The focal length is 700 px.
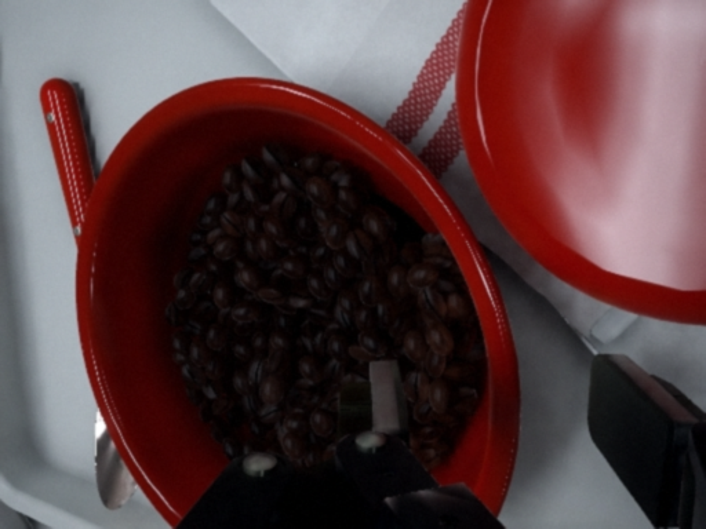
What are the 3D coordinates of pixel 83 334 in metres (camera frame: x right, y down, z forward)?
(-0.097, 0.025, 0.249)

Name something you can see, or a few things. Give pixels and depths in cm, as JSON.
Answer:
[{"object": "spoon", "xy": [59, 109], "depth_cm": 29.9}]

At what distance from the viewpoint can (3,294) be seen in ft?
1.17

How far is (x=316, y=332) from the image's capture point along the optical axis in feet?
0.81

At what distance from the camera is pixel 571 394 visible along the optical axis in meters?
0.22

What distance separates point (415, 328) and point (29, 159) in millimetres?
221

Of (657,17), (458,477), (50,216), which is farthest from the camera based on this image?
(50,216)

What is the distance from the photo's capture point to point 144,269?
10.01 inches

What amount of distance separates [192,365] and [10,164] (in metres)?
0.17

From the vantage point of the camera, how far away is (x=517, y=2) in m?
0.11

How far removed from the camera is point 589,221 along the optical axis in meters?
0.11

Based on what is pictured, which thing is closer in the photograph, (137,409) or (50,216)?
(137,409)

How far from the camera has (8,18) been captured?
1.057 ft

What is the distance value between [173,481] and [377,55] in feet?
0.54

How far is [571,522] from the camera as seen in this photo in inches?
8.87

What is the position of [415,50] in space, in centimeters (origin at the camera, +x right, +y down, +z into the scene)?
(1.9, -6.4, 20.9)

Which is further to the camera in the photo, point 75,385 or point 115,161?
point 75,385

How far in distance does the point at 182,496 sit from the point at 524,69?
196mm
